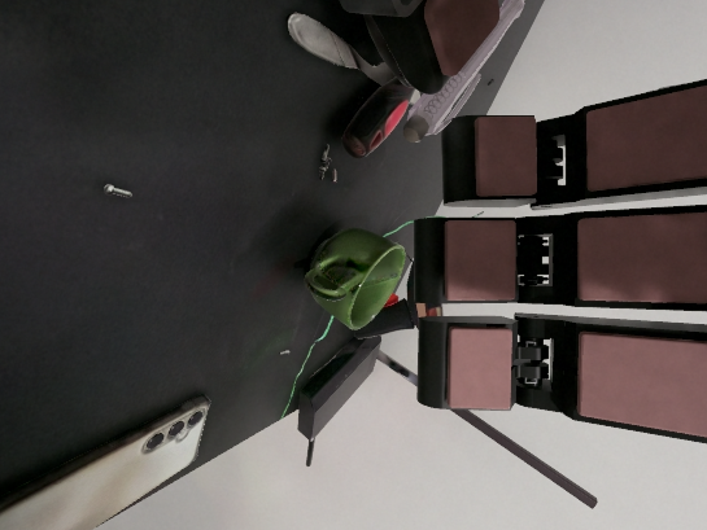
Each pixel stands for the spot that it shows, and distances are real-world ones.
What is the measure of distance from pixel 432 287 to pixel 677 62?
64.1 centimetres

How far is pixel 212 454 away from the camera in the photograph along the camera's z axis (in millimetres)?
395

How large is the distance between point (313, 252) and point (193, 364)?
14.8 cm

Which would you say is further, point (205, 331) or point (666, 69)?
point (666, 69)

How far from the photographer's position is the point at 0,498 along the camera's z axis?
0.690 ft

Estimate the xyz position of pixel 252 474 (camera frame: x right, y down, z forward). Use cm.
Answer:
(-23.9, 49.8, 84.8)

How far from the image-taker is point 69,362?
0.685 ft

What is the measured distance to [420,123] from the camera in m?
0.11

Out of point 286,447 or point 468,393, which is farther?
point 286,447

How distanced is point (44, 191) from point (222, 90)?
0.10 m

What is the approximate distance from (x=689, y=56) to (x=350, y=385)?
0.68 meters

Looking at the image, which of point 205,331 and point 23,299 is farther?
point 205,331

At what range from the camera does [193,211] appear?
229mm

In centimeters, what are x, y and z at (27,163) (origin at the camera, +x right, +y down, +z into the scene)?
(-13.5, -4.2, 15.3)

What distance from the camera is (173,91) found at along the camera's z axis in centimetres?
18.5

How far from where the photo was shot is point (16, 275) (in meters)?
0.17

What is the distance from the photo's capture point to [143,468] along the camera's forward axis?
29.1 cm
